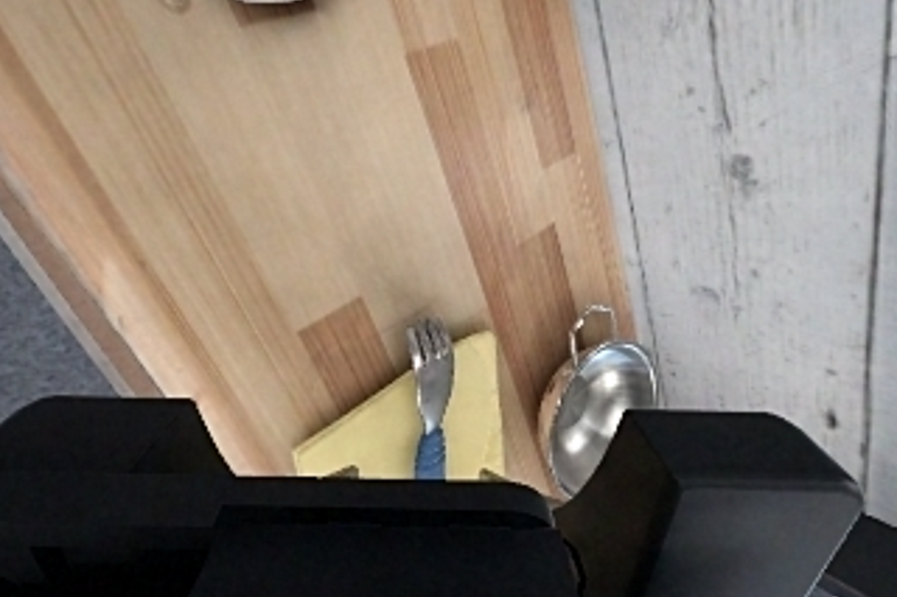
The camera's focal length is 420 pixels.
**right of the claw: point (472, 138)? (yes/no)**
yes

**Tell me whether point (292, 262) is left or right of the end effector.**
For point (292, 262), it's left.

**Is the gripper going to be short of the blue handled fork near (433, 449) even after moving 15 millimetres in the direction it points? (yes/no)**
yes

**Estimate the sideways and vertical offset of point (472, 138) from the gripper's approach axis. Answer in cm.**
The gripper should go 2.3 centimetres right and 10.3 centimetres up.

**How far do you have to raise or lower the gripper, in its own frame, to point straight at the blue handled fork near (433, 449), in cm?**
It's 2.5 centimetres down in the gripper's frame.

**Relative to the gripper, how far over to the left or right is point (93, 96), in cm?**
Probably 9.8 centimetres left.

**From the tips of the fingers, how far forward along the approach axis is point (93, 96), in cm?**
Approx. 3.1 centimetres.

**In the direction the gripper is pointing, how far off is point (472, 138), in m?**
It's 0.104 metres.

